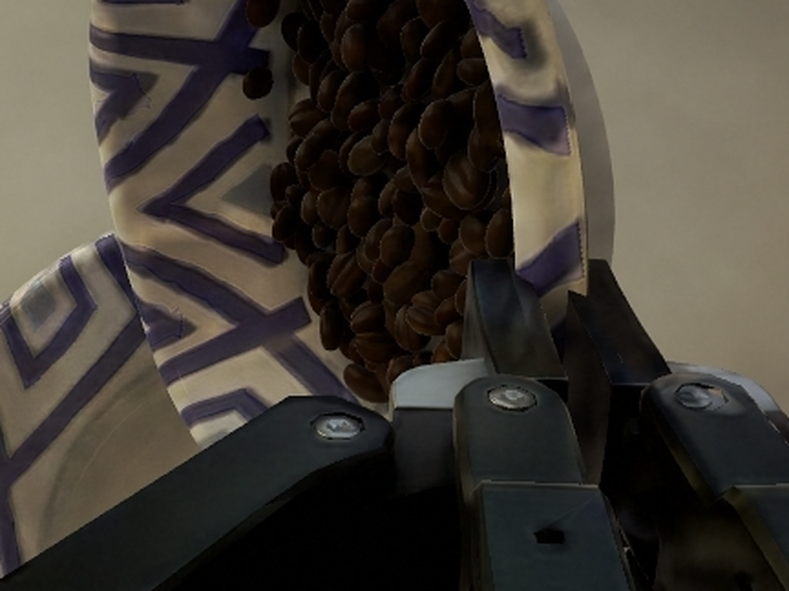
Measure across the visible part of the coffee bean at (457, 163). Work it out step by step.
Real size ≈ 2.7 cm
Opposite edges: (443, 98), (478, 255)
Size in pixels = √((478 − 443)² + (255 − 98)²) = 161 px
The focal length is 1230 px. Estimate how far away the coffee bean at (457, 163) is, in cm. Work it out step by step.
Depth = focal length × real size ÷ size in pixels = 1230 × 2.7 ÷ 161 = 20.6 cm
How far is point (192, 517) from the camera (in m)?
0.106
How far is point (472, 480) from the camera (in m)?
0.110
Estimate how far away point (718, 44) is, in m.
0.329
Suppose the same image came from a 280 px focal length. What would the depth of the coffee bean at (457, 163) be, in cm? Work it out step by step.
Depth = focal length × real size ÷ size in pixels = 280 × 2.7 ÷ 161 = 4.7 cm
